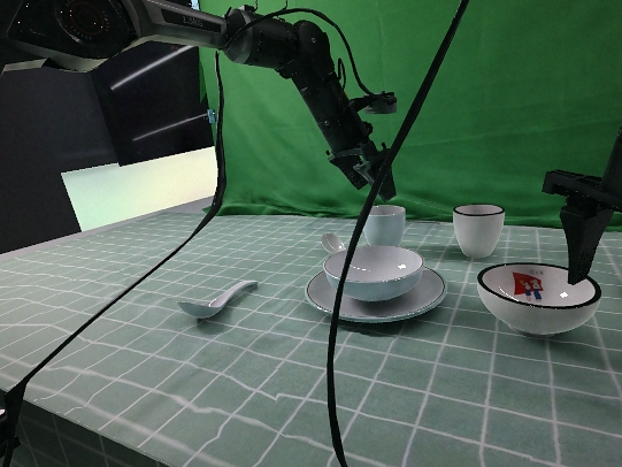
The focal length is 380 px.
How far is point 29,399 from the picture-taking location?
369 millimetres

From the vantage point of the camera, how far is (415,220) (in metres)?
0.818

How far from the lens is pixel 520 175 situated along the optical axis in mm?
697

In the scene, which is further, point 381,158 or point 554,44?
point 554,44

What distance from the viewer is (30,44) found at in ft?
1.063

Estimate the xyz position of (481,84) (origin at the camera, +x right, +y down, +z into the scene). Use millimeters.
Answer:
(319, -277, 689)

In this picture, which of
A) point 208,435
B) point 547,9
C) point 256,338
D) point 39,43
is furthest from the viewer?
point 547,9

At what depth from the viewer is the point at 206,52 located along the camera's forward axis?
966mm

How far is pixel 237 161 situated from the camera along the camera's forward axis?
3.371 feet

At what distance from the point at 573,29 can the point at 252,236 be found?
689mm

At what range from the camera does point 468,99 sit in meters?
0.707

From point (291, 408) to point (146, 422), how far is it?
11.8 cm

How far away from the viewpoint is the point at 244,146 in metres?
0.999

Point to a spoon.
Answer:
(199, 312)

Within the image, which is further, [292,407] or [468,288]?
[468,288]

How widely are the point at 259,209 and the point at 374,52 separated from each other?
0.463 metres

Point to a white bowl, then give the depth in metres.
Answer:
(547, 307), 0.319 metres

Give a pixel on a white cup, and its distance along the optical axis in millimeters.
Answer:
[486,217], 535 millimeters

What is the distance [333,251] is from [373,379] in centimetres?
34.1

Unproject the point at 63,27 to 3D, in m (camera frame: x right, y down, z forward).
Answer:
(-0.198, -0.167, 0.331)
